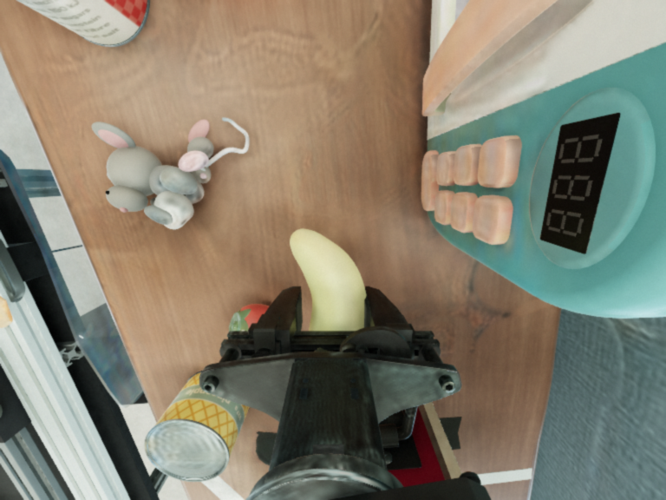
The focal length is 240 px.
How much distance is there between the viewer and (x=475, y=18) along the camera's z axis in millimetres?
77

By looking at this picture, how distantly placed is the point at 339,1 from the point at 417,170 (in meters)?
0.115

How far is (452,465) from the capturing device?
169 mm

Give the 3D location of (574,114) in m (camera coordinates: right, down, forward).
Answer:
(0.060, -0.034, 0.061)

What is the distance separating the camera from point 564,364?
8.42 inches

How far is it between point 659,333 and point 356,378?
0.197 metres

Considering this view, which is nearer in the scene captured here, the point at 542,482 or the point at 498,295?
the point at 498,295

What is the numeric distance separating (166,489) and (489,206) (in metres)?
1.960

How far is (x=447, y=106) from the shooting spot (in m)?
0.131

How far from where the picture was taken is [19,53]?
6.38 inches

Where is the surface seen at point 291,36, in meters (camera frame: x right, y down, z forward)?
(-0.026, -0.137, 0.156)

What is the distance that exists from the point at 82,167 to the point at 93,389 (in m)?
0.263

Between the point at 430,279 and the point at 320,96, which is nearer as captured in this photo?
the point at 320,96

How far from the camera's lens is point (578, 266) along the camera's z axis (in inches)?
2.48

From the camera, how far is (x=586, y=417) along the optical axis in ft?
0.650

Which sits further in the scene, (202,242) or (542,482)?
(542,482)

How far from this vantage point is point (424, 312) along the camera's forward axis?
21.0 cm
